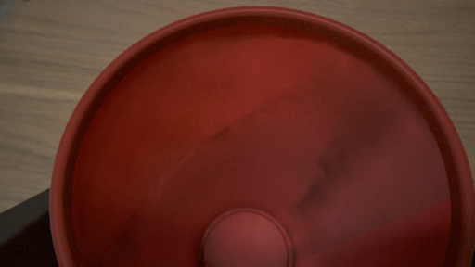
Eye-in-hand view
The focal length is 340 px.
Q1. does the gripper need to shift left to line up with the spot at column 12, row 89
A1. Yes.

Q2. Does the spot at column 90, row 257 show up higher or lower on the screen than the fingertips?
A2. Lower.

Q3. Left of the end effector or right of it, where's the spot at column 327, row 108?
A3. Right.

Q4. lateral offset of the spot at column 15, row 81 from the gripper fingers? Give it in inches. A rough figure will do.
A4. Left: 6 inches.

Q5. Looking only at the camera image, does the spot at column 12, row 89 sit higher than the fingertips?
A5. Yes.

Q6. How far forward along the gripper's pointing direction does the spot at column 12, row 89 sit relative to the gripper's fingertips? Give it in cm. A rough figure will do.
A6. 14 centimetres.

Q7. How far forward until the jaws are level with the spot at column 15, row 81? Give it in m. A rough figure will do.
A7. 0.15 metres.

